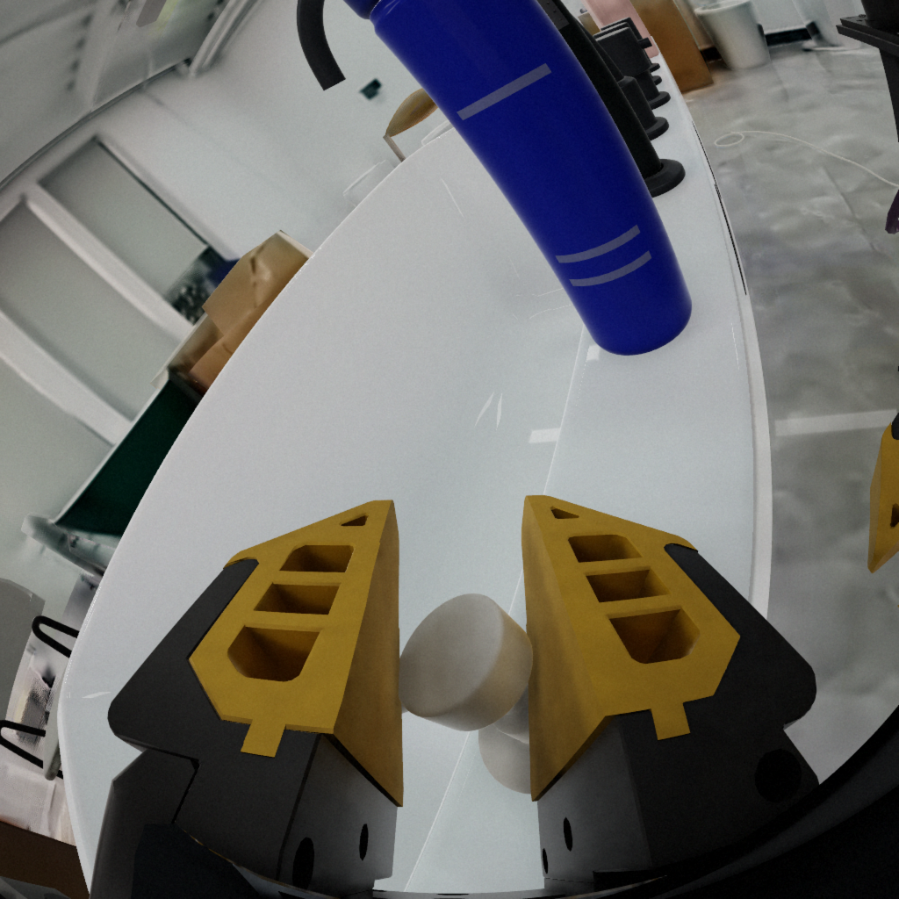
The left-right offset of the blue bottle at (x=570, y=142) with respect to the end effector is 1.2 inches to the right.
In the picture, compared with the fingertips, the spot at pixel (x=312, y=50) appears higher.
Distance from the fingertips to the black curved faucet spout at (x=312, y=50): 17.2 inches.
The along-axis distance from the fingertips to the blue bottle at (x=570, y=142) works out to 2.3 inches.
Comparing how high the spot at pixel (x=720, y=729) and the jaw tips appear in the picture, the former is lower.
